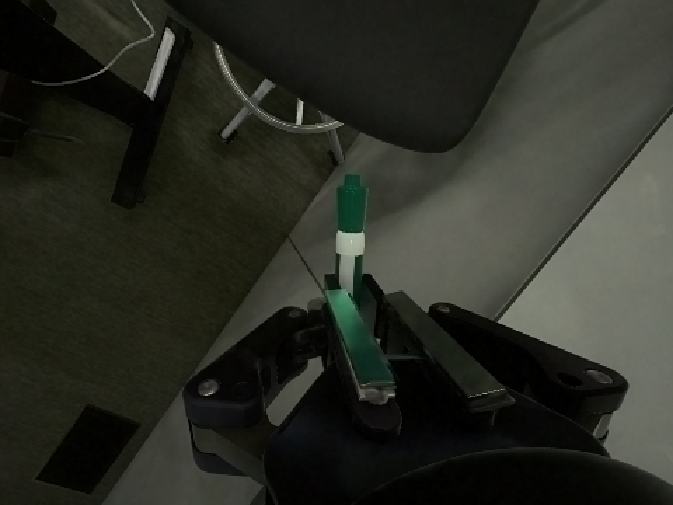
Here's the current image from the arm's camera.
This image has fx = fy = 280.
The distance between the lens and the spot at [379, 101] is 0.35 m.
Checking the black chair seen at [306, 51] against the marker seen at [349, 257], the farther from the camera turns out to be the black chair.
Along the camera's viewing axis, the spot at [495, 225] is 0.36 m out.
Seen from the camera, the spot at [23, 340] lies at a depth of 0.91 m.
The range from the camera to the spot at [170, 271] is 1.02 m.
